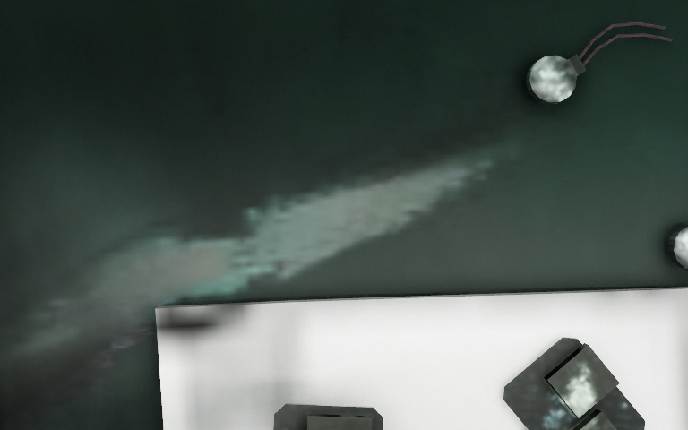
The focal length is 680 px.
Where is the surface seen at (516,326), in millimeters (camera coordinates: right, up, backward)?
(28, -18, -112)

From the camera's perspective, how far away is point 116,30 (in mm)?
114

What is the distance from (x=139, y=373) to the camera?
113 mm

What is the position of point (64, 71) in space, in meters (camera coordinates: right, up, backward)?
(-0.046, 0.024, -0.113)

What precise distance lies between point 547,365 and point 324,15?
0.069 m

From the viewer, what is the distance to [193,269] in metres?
0.113

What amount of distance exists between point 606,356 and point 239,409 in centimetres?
6.1

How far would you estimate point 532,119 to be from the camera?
0.381ft

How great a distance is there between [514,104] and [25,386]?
0.309ft

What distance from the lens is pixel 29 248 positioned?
0.112 m

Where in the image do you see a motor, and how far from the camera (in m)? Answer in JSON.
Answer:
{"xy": [554, 83], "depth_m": 0.113}

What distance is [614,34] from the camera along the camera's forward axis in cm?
11.7

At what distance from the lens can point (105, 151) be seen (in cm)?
11.3

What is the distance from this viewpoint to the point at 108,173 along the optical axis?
0.371 feet

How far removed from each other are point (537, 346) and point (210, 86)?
69 millimetres

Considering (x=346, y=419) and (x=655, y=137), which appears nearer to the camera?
(x=346, y=419)

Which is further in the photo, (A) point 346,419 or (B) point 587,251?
(B) point 587,251
